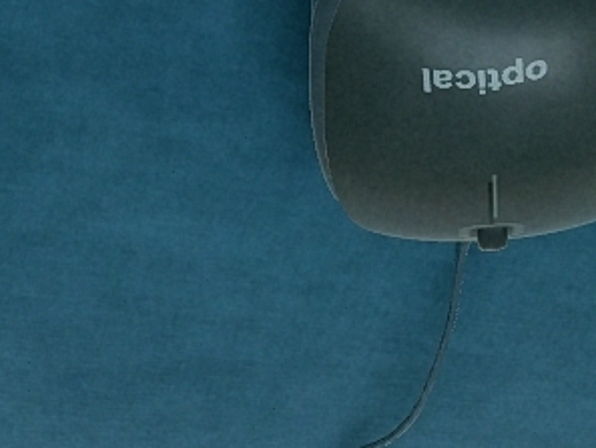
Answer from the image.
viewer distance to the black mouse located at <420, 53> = 251 millimetres
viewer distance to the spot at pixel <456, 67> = 251 millimetres
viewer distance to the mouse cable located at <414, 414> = 393 millimetres
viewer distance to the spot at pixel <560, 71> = 252 millimetres
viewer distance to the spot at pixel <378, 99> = 260 millimetres
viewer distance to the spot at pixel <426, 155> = 266 millimetres
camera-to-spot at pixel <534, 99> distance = 255 millimetres
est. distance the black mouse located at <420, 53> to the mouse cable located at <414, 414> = 161 millimetres
